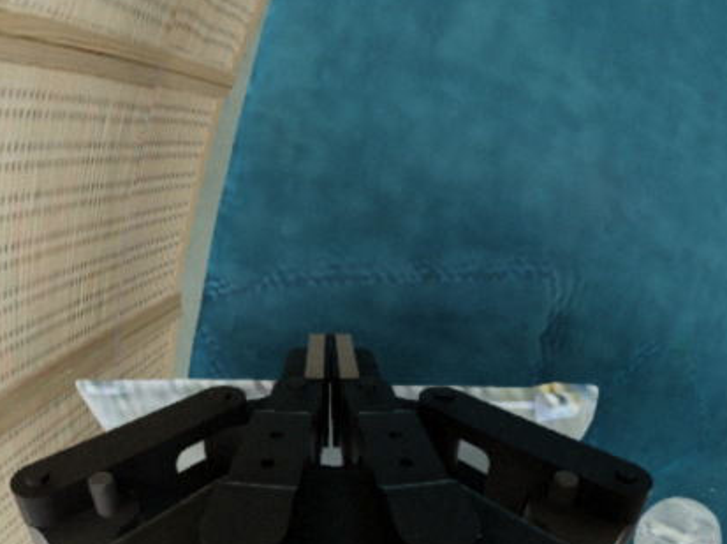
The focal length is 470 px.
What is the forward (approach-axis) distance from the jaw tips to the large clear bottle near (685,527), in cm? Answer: about 2.8 cm
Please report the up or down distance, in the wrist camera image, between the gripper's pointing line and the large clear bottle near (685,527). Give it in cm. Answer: down 14.4 cm
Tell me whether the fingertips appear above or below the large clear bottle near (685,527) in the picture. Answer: above
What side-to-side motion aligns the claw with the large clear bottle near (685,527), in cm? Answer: right 23.8 cm
